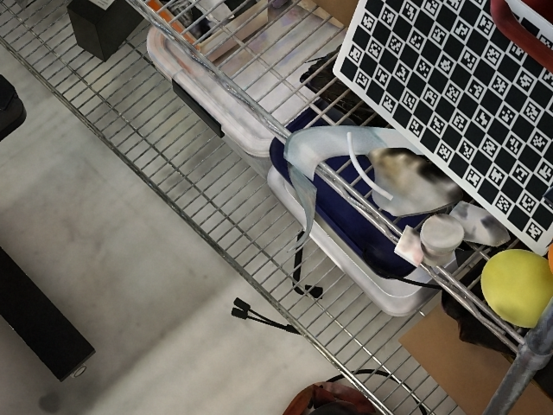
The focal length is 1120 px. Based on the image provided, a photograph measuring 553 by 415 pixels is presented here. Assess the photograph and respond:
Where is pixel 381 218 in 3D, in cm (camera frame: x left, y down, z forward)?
(-10.6, 1.1, 113.8)

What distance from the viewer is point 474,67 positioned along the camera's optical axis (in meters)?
1.04

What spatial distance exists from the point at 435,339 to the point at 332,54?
421mm

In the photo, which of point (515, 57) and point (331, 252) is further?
point (331, 252)

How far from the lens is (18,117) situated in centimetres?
116.1

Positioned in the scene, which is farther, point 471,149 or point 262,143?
point 262,143

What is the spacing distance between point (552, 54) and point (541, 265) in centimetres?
19.7

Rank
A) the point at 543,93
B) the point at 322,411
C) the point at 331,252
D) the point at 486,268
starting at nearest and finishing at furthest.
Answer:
the point at 543,93
the point at 486,268
the point at 331,252
the point at 322,411

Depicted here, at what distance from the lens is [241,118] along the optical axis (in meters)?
1.67

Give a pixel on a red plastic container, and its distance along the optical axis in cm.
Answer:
(536, 52), 97.1 cm

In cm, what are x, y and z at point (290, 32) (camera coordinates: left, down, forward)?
(-2.2, -27.1, 173.7)

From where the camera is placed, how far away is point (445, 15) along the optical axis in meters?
1.05

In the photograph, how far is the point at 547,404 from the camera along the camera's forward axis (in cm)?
145.0

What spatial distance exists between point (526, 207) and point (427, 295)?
521 mm

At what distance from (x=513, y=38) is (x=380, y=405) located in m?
0.81

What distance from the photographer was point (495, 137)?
104.9 centimetres

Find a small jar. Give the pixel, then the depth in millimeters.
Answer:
(440,232), 1087 millimeters

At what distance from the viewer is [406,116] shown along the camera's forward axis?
112.2cm

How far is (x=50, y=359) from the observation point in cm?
175.3
